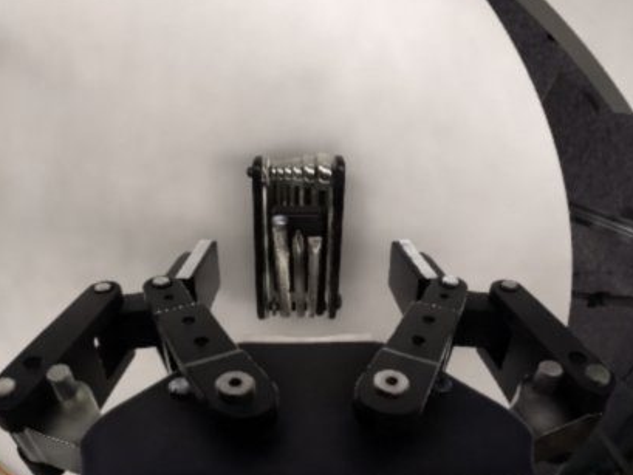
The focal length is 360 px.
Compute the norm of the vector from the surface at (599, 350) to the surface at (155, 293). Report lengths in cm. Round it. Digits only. 190
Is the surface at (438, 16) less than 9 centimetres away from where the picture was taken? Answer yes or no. no
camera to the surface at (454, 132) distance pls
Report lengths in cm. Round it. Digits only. 18
